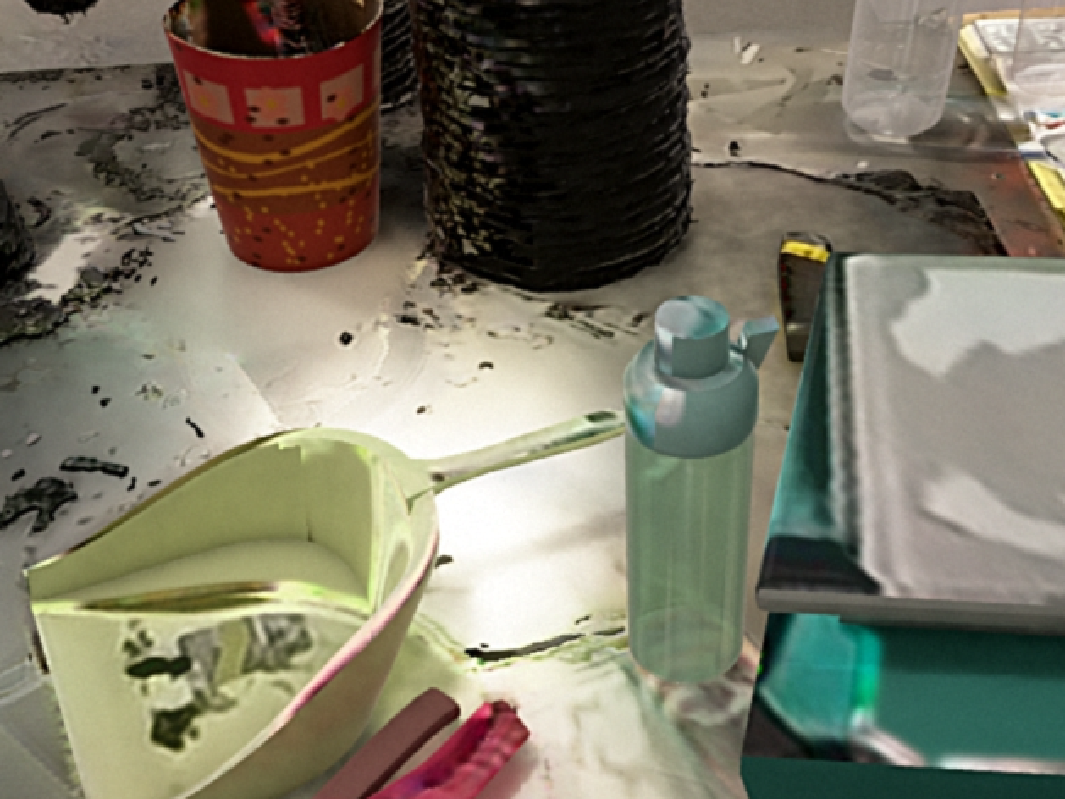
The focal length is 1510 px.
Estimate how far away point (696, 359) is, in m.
0.73
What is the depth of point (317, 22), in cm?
118.8
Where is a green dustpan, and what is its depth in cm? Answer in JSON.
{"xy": [293, 561], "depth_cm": 93.9}
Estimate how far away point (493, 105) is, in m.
1.07
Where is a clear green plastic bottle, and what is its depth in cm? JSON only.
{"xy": [695, 528], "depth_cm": 77.9}
